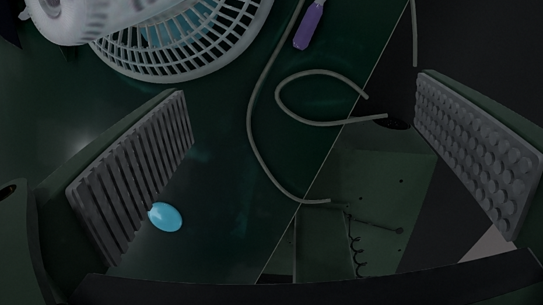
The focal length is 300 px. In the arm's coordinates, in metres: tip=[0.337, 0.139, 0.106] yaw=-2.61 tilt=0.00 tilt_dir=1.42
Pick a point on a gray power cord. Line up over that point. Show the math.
Gray power cord: pixel (294, 18)
Spot straight below the gripper: (298, 45)
Offset right in the image ≈ -0.002 m
Offset up in the image ≈ 0.026 m
Image right, in the arm's axes = (cos(yaw), sin(yaw)) = (cos(-2.61), sin(-2.61)) = (-0.862, -0.507)
Image up, in the arm's axes = (-sin(yaw), cos(yaw)) = (0.507, -0.862)
Move = offset right × image right + offset up × image up = -0.002 × (-0.862, -0.507) + 0.026 × (0.507, -0.862) = (0.015, -0.021) m
Goal = tip + move = (0.337, 0.139) + (0.015, -0.021) = (0.352, 0.118) m
Length of the move = √(0.015² + (-0.021)²) = 0.026 m
Lined up before moving (within 0.02 m)? 0.026 ≥ 0.02, so no
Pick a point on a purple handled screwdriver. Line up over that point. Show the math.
Purple handled screwdriver: pixel (313, 14)
Spot straight below the gripper: (298, 45)
Offset right in the image ≈ 0.015 m
Offset up in the image ≈ 0.028 m
Image right, in the arm's axes = (cos(yaw), sin(yaw)) = (cos(-2.61), sin(-2.61)) = (-0.862, -0.507)
Image up, in the arm's axes = (-sin(yaw), cos(yaw)) = (0.507, -0.862)
Move = offset right × image right + offset up × image up = 0.015 × (-0.862, -0.507) + 0.028 × (0.507, -0.862) = (0.001, -0.032) m
Goal = tip + move = (0.337, 0.139) + (0.001, -0.032) = (0.338, 0.107) m
Length of the move = √(0.001² + (-0.032)²) = 0.032 m
Lined up before moving (within 0.02 m)? 0.032 ≥ 0.02, so no
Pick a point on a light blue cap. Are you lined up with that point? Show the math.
Light blue cap: pixel (174, 220)
Spot straight below the gripper: (298, 45)
Offset right in the image ≈ -0.190 m
Offset up in the image ≈ -0.213 m
Image right, in the arm's axes = (cos(yaw), sin(yaw)) = (cos(-2.61), sin(-2.61)) = (-0.862, -0.507)
Image up, in the arm's axes = (-sin(yaw), cos(yaw)) = (0.507, -0.862)
Move = offset right × image right + offset up × image up = -0.190 × (-0.862, -0.507) + (-0.213) × (0.507, -0.862) = (0.056, 0.280) m
Goal = tip + move = (0.337, 0.139) + (0.056, 0.280) = (0.393, 0.419) m
Length of the move = √(0.056² + 0.280²) = 0.286 m
Lined up (within 0.02 m)? 0.286 ≥ 0.02, so no
